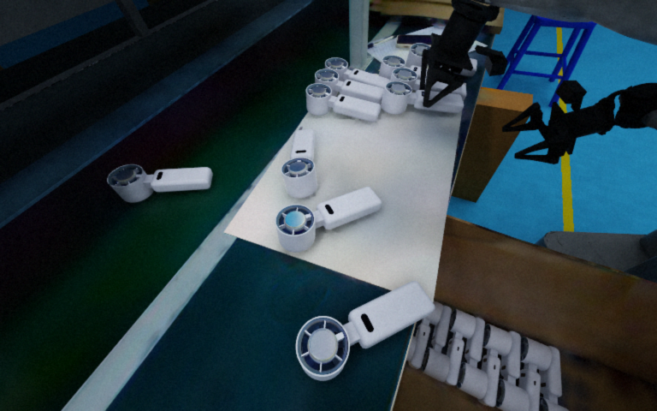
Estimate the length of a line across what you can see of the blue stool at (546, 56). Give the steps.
True size ~ 41.4 cm
Edges: (516, 41), (573, 69)
Apparent size = sqrt((573 - 516)**2 + (69 - 41)**2) = 64 px
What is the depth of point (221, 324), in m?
0.337
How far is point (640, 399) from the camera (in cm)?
55.3
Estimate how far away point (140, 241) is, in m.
0.430
